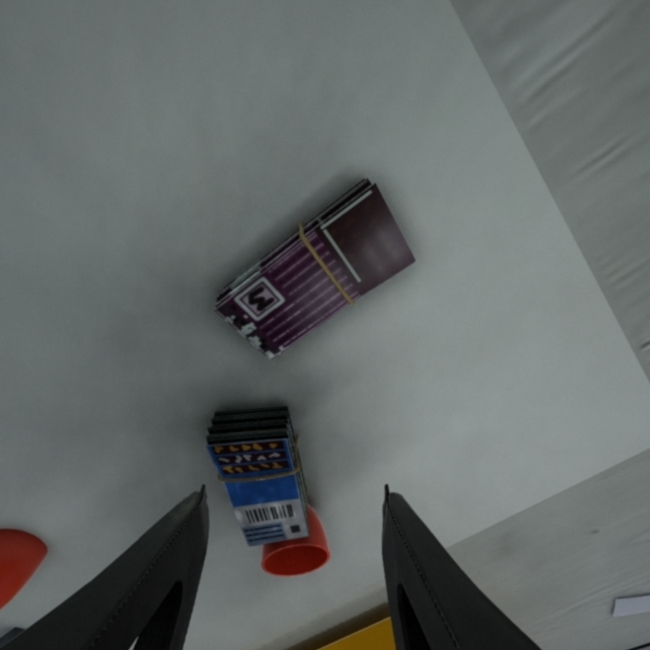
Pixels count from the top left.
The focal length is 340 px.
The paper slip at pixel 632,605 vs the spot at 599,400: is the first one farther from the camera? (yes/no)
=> Yes
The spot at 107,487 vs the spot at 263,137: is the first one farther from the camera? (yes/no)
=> Yes
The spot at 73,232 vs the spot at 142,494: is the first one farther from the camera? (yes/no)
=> No
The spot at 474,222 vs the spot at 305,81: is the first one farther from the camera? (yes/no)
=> Yes
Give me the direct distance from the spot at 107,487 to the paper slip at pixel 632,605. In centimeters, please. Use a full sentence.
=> The estimated distance from the paper slip at pixel 632,605 to the spot at 107,487 is 31 cm.
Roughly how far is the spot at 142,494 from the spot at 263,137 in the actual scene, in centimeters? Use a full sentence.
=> The distance from the spot at 142,494 to the spot at 263,137 is 15 cm.
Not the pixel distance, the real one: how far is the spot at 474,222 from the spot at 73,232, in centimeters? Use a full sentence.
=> The real-world distance between the spot at 474,222 and the spot at 73,232 is approximately 12 cm.
